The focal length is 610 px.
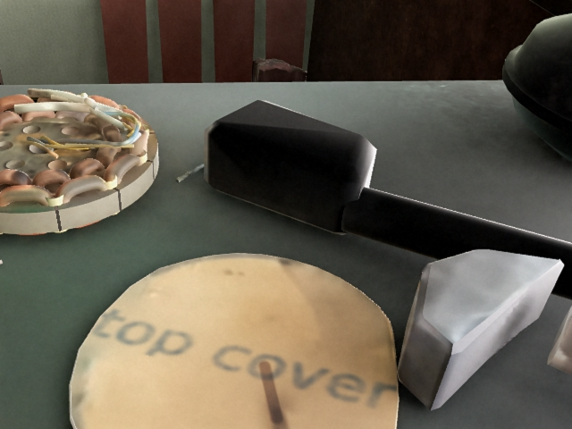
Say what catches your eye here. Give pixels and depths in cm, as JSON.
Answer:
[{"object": "grey sledge hammer", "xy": [483, 304], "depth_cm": 25.5}, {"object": "motor stator", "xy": [86, 147], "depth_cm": 35.7}, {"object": "black mallet", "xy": [271, 139], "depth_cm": 33.8}]

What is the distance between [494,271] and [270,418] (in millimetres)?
118

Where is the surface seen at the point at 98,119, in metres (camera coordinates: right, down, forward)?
(-0.118, -0.060, 0.383)

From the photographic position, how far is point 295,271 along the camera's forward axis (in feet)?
1.051

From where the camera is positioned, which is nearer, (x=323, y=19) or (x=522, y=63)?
(x=522, y=63)

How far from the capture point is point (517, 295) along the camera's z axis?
0.264 meters

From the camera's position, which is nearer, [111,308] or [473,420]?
[473,420]

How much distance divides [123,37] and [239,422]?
1830 millimetres

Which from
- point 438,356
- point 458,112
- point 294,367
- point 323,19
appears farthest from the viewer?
point 323,19

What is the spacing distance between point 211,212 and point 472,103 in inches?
10.57

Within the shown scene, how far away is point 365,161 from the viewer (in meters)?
0.336

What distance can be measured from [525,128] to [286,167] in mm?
245

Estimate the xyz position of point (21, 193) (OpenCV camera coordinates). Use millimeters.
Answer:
(-136, -11, 313)

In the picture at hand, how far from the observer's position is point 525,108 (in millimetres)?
425

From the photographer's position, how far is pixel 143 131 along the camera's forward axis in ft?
1.221

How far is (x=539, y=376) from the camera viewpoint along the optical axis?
0.924 ft

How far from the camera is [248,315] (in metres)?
0.292

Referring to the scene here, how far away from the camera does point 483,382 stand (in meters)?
0.276
